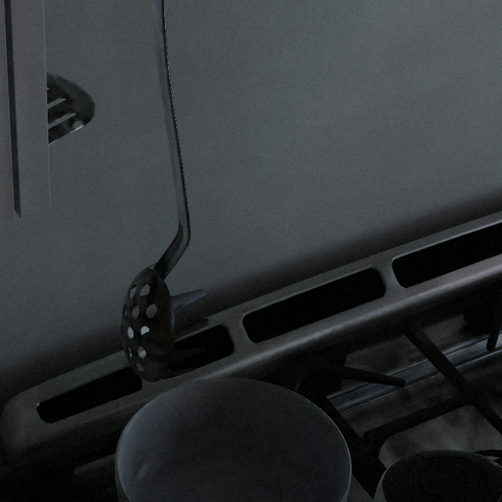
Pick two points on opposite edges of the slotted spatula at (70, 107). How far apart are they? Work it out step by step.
True size ≈ 3.0 cm
Opposite edges: (49, 108), (95, 106)
Size in pixels = sqrt((95 - 49)^2 + (108 - 106)^2) = 46 px
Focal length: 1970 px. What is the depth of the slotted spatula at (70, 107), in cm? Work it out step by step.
Distance from the camera = focal length * true size / size in pixels = 1970 * 3.0 / 46 = 128.5 cm
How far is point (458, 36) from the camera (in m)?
1.67
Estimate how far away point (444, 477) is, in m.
1.04
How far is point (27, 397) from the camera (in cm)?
158.4
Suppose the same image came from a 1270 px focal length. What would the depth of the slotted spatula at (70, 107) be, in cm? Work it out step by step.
Distance from the camera = focal length * true size / size in pixels = 1270 * 3.0 / 46 = 82.8 cm
